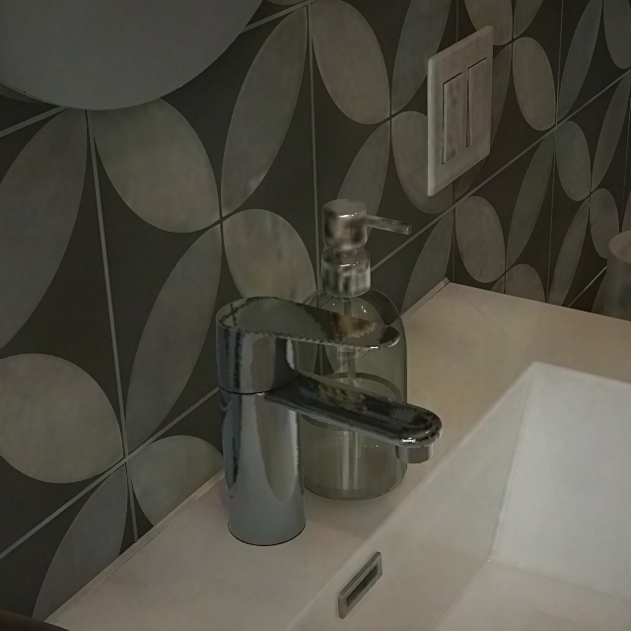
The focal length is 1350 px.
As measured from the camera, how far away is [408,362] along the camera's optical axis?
1035 mm

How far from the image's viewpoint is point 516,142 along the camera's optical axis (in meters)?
1.24

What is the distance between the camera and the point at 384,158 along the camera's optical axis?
1014 mm

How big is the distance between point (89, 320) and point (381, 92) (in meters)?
0.34

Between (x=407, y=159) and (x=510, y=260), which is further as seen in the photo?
(x=510, y=260)

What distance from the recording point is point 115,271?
0.76 m

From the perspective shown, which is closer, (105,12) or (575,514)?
(105,12)

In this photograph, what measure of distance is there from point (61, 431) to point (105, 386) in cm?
4.0

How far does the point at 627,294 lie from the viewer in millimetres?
1410

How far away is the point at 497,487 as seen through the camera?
3.306 feet

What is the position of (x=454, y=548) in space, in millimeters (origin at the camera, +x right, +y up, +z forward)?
(98, -165, 954)

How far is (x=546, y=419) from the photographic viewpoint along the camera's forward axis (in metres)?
1.02

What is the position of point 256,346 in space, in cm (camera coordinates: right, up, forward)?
(-3.3, -1.8, 76.9)

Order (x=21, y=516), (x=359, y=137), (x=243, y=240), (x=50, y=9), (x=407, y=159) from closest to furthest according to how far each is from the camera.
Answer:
(x=50, y=9) → (x=21, y=516) → (x=243, y=240) → (x=359, y=137) → (x=407, y=159)

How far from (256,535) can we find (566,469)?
0.932 feet

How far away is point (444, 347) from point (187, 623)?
36.7 cm

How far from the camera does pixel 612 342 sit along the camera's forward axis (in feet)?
3.46

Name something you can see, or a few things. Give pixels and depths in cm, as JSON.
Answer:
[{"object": "chrome tap handle", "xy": [269, 355], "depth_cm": 77.3}]
